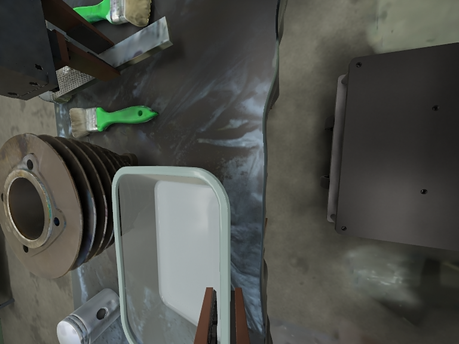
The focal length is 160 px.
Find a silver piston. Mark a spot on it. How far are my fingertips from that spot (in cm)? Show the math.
Where the fingertips would meet: at (224, 304), depth: about 10.2 cm
Silver piston: at (95, 316), depth: about 24.8 cm
Ahead = object depth - fingertip depth = 24.8 - 10.2 = 14.6 cm
Right of the fingertips: about -20.8 cm
Down from the fingertips: about 14.3 cm
Straight-line distance = sqrt(ahead^2 + right^2 + down^2) = sqrt(14.6^2 + (-20.8)^2 + 14.3^2) = 29.2 cm
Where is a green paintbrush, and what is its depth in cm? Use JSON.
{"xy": [92, 119], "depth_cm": 24.9}
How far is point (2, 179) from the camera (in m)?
0.152
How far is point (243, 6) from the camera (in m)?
0.176
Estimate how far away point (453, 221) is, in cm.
37.0
